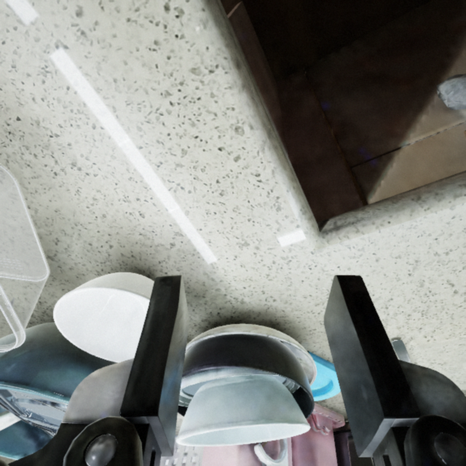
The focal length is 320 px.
Input: Report the distance the spot at pixel (x=419, y=216) lies ahead of the fingertips along the gripper's heading. Answer in cm. Number only.
Output: 16.4
Input: What's the remaining forward stroke to the light blue small bowl seen at (x=237, y=404) in cm? Number only.
Output: 8.3
Input: What direction, left or right, puts the gripper in line with the spot at pixel (x=416, y=140)?
Output: right
Input: In the direction the gripper is pointing, how far off is the spot at pixel (x=267, y=426) in cm? Number only.
Output: 11.1
Input: Say whether the arm needs to shift left or right to align with the spot at pixel (x=267, y=426).
Output: right
Input: How big is the sideways gap from the hand to the light blue small bowl seen at (x=237, y=404), and which way in cm? Number only. Count right as positive.
Output: -0.3
Input: Camera view: the spot at pixel (x=419, y=216) left or right of the gripper?
Output: right
Input: fingertips to the spot at pixel (x=416, y=140), forward component along the approach axis only in cm? Number only.
Output: 32.8
